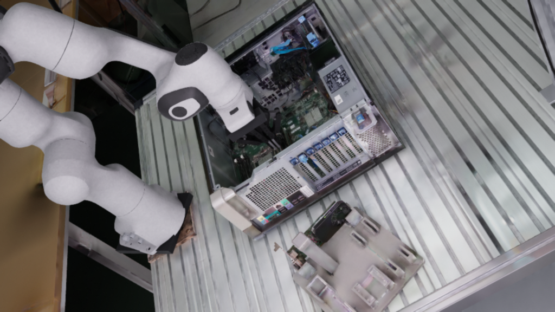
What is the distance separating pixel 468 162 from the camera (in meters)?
1.23

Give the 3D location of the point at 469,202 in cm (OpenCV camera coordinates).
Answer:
(38.2, 9.2, 117.8)

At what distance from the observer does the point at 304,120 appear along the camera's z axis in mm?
1514

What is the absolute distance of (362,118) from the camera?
121.0 cm

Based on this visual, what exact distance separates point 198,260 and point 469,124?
0.72 metres

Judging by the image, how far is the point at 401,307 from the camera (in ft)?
3.68

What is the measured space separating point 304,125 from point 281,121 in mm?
82

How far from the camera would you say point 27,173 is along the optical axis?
237.4cm

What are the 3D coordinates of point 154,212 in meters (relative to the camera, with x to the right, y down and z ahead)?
(-0.310, 0.142, 1.491)

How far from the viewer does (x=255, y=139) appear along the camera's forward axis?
1.42m

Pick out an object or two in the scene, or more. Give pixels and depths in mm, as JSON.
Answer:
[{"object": "gpu", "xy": [316, 233], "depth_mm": 1226}]

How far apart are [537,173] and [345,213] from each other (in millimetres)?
381

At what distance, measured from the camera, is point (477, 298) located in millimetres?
1078

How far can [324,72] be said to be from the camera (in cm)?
134.6

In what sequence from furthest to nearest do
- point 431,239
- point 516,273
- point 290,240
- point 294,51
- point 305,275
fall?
point 294,51
point 290,240
point 305,275
point 431,239
point 516,273

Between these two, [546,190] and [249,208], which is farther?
[249,208]

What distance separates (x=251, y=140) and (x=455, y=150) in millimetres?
461

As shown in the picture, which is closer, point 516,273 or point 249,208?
point 516,273
